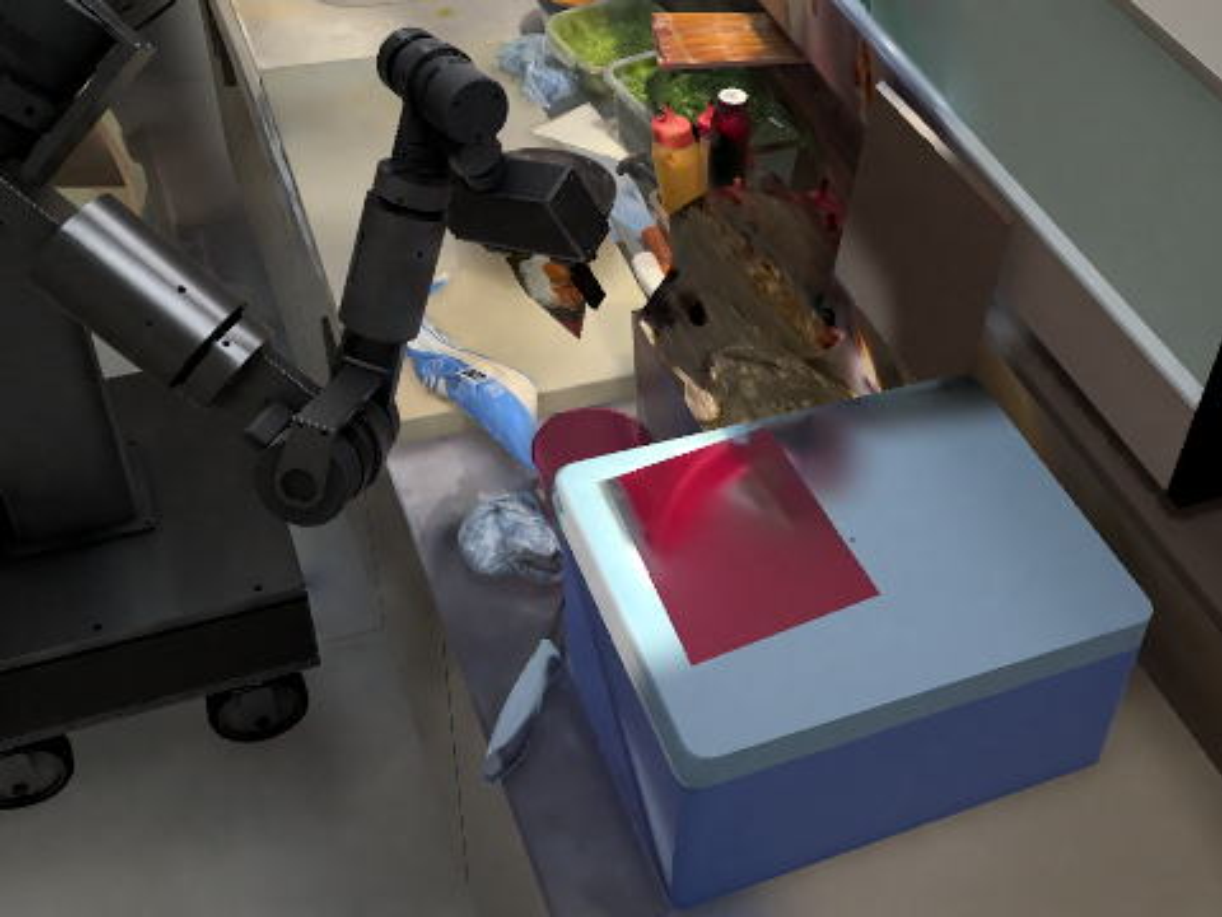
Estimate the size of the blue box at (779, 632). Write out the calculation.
Actual size ≈ 46.0 cm
Opposite edges: (585, 701), (1089, 523)
Size in the image = √((1089 − 585)² + (701 − 523)²) = 535 px
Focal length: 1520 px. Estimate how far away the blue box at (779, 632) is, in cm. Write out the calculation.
Depth = focal length × actual size / size in the image = 1520 × 46.0 / 535 = 130.7 cm
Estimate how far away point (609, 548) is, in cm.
123.5
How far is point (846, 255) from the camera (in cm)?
160.1
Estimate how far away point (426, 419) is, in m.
1.576
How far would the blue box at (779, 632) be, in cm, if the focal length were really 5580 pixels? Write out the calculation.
Depth = focal length × actual size / size in the image = 5580 × 46.0 / 535 = 479.8 cm
